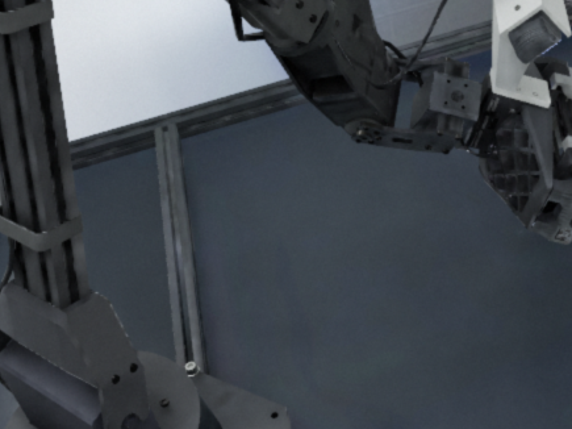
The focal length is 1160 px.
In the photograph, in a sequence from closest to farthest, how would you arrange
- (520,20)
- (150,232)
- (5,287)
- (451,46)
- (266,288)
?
(5,287) → (520,20) → (266,288) → (150,232) → (451,46)

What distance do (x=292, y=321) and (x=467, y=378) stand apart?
0.145 meters

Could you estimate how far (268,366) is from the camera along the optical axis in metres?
0.847

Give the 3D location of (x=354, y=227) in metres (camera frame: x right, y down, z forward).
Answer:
(0.055, 0.010, 0.932)

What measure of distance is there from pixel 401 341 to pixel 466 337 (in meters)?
0.046

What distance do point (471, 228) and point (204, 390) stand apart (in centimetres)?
25.1

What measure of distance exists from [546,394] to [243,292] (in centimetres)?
25.4

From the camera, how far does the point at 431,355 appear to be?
817mm

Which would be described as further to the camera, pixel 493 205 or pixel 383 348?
pixel 493 205

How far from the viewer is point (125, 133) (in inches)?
42.04

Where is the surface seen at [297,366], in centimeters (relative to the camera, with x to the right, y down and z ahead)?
(0.9, 10.8, 84.0)

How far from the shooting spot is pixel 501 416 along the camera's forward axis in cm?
76.6

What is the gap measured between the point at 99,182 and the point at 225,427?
0.365 metres

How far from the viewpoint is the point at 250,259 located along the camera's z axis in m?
0.934

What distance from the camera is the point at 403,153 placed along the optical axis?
3.231 feet

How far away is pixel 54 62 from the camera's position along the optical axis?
55.1cm

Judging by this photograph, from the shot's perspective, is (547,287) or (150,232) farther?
(150,232)

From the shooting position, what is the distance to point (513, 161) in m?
0.773

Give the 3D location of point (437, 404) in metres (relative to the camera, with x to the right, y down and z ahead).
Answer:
(0.102, 0.127, 0.785)

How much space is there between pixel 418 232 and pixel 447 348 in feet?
0.399

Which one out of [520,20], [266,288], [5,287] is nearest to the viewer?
[5,287]

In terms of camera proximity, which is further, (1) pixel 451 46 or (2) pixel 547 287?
(1) pixel 451 46

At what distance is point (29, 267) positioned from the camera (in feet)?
1.997
